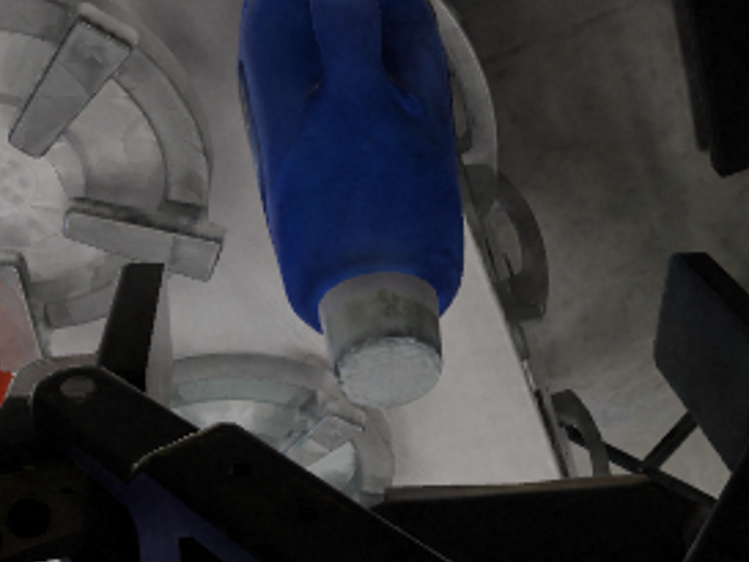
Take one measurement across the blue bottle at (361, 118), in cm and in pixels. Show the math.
Actual size ~ 4.5 cm
Edges: (246, 134), (452, 106)
Apparent size = sqrt((452 - 246)**2 + (134 - 106)**2) = 208 px
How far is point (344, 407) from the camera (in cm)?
34.6
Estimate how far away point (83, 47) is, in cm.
24.3
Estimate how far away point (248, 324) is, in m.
0.347
